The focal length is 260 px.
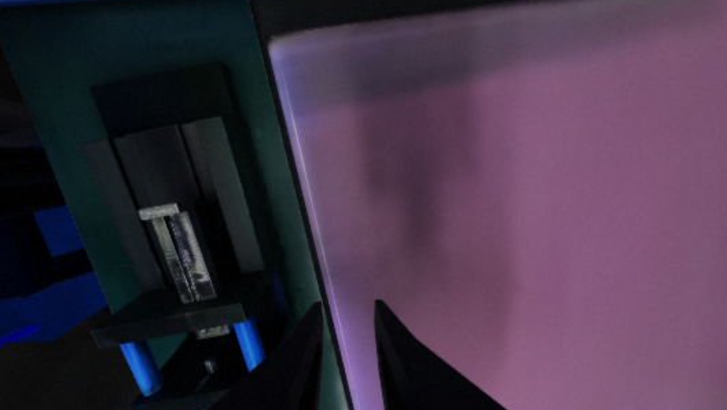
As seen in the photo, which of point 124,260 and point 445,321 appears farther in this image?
point 124,260

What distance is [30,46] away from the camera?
0.651 feet

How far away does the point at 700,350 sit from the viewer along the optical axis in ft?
0.706

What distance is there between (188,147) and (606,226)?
0.916ft

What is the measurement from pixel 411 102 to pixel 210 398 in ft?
0.759

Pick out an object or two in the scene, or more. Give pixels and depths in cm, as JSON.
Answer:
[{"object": "black clamp fixture", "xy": [198, 267], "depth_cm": 16.9}]

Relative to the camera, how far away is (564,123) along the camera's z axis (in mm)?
140

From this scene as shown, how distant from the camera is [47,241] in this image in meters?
0.959

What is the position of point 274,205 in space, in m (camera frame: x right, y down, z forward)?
(-0.085, 0.001, 0.241)

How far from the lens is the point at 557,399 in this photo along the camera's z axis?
0.585 ft

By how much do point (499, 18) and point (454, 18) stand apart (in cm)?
2.2

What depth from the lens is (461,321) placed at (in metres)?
0.147

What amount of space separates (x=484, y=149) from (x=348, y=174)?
0.223 ft

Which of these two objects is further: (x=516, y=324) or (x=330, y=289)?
(x=516, y=324)

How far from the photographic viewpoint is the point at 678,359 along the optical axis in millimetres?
209

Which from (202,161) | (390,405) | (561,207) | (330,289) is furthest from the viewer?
(202,161)

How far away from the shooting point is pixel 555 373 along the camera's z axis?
17.3 centimetres

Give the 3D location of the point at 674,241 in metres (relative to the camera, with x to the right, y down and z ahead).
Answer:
(0.200, 0.024, 0.181)
